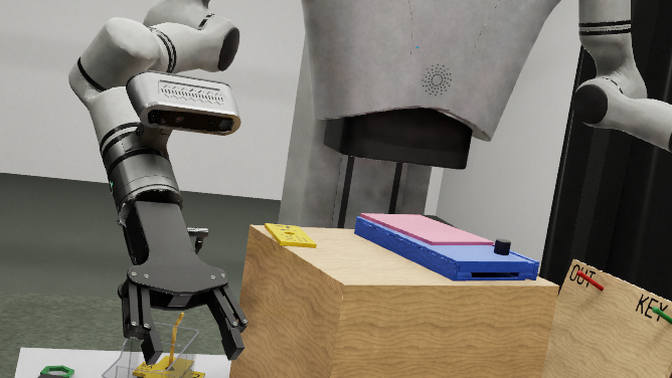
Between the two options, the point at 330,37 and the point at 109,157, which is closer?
the point at 109,157

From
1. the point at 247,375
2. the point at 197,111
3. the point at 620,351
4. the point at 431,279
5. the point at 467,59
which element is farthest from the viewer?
the point at 467,59

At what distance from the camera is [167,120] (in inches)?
28.04

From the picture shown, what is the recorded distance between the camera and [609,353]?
1013 mm

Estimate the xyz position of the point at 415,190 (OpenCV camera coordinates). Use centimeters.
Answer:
(12.0, 0.2, 127.6)

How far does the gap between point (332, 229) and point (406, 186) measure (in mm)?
368

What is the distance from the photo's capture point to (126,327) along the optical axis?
65.5cm

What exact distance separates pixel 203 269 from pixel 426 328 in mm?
203

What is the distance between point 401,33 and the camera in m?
1.038

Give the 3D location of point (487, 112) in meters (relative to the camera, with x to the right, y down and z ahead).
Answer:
(0.199, -0.101, 1.112)

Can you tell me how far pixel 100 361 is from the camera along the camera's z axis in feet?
3.381

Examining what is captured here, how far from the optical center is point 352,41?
104.5 cm

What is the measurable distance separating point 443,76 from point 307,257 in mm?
387

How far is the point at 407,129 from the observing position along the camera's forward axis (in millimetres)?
1107

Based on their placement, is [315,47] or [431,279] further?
[315,47]

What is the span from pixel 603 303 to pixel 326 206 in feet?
1.356

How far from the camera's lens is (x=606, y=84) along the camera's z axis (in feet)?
3.836
